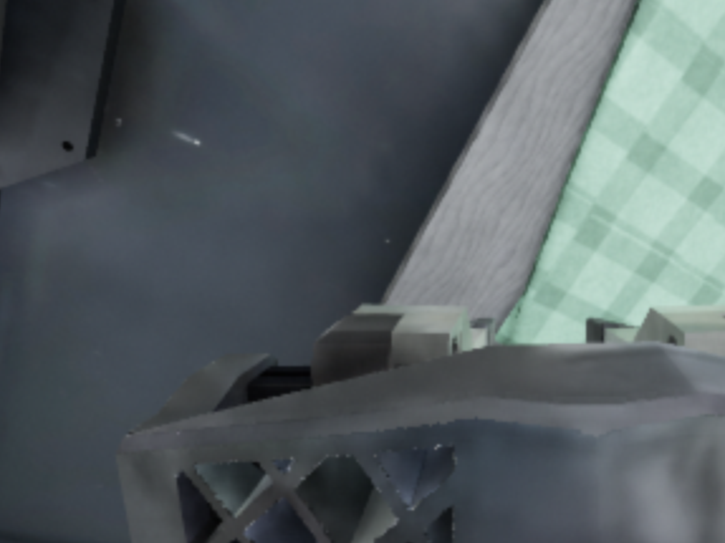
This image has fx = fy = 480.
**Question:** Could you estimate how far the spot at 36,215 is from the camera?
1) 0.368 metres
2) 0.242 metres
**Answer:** 1

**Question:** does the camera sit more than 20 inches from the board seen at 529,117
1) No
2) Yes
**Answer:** 1

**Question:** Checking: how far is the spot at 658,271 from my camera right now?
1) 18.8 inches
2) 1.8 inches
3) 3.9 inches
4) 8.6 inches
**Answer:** 4

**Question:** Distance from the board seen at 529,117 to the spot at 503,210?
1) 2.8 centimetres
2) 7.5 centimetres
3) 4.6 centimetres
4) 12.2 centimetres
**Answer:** 3

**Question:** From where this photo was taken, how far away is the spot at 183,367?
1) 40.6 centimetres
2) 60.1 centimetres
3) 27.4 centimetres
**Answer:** 1

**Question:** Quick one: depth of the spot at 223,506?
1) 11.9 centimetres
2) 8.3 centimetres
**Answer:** 2

